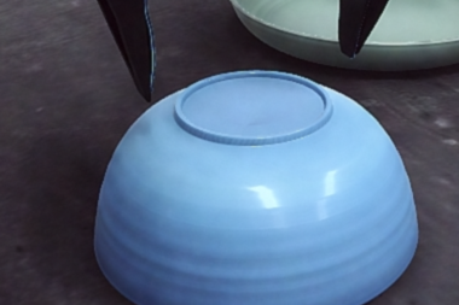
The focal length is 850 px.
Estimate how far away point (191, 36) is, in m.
0.562
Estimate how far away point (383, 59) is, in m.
0.480
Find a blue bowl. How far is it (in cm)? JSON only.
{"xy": [234, 234], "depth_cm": 29.2}
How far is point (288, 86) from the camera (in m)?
0.351
